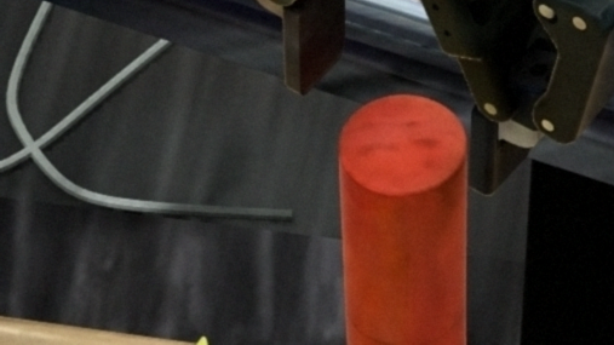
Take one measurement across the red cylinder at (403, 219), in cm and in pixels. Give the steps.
Actual size ≈ 3.7 cm
Edge pixels: (341, 219), (466, 219)
Size in pixels = 466 - 341 = 125 px
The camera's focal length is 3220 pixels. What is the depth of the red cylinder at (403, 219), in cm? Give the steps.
Depth = focal length × actual size / size in pixels = 3220 × 3.7 / 125 = 95.3 cm
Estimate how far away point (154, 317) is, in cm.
226.8
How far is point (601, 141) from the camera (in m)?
1.281
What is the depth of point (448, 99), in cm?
129.6
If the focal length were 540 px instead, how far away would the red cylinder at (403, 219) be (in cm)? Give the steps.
Depth = focal length × actual size / size in pixels = 540 × 3.7 / 125 = 16.0 cm
